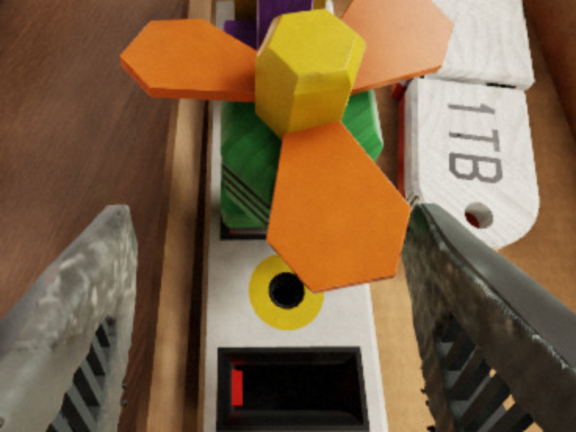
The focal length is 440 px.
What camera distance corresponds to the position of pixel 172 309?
13.6 cm

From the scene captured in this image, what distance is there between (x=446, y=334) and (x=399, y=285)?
0.314ft

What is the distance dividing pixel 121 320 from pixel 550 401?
0.214 ft

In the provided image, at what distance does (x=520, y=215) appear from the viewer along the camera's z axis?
0.559 ft

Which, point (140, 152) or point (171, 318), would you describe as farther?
point (140, 152)

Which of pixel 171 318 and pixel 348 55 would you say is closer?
pixel 348 55

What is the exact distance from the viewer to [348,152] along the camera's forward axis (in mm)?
84

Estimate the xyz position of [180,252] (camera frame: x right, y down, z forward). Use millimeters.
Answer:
(-36, 12, 147)

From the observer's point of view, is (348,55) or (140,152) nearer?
(348,55)

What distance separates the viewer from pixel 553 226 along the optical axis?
195mm

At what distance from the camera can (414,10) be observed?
9.9 centimetres

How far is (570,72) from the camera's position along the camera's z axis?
0.208 m

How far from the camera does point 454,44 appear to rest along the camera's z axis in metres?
0.191

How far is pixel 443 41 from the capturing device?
0.099 m

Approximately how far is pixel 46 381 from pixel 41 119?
7.13 inches

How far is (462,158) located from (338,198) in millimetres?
112

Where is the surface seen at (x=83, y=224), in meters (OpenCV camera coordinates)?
(-0.087, 0.003, 0.182)

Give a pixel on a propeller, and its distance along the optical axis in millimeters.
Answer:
(340,216), 81 millimeters
